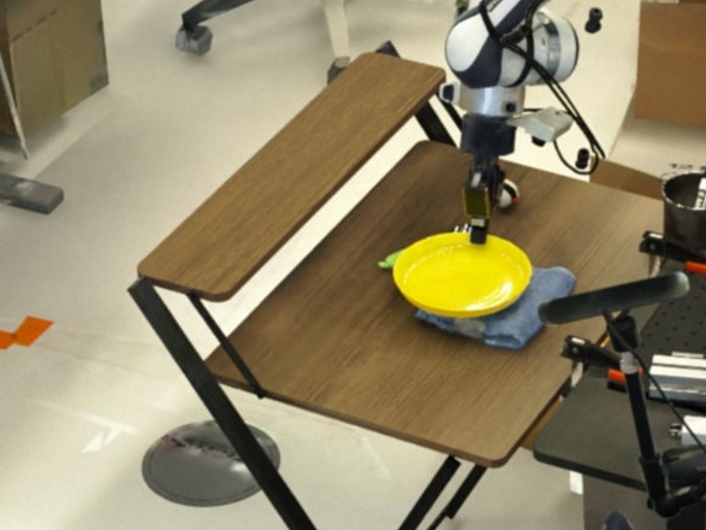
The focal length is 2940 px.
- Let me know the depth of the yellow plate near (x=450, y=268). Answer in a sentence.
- The yellow plate near (x=450, y=268) sits 12.9 feet from the camera.
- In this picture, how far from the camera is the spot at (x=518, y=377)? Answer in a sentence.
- Relative to the camera, the spot at (x=518, y=377) sits at a depth of 12.6 feet.
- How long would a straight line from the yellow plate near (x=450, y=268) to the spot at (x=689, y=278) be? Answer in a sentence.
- Measured point to point, the yellow plate near (x=450, y=268) and the spot at (x=689, y=278) are 1.1 feet apart.
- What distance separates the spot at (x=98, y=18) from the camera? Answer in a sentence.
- The camera is separated from the spot at (x=98, y=18) by 18.9 feet.
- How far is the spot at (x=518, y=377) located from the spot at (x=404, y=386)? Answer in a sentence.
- The 3D distance between the spot at (x=518, y=377) and the spot at (x=404, y=386) comes to 0.5 feet.
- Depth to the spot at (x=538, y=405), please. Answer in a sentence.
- From the look of it, the spot at (x=538, y=405) is 12.4 feet from the camera.
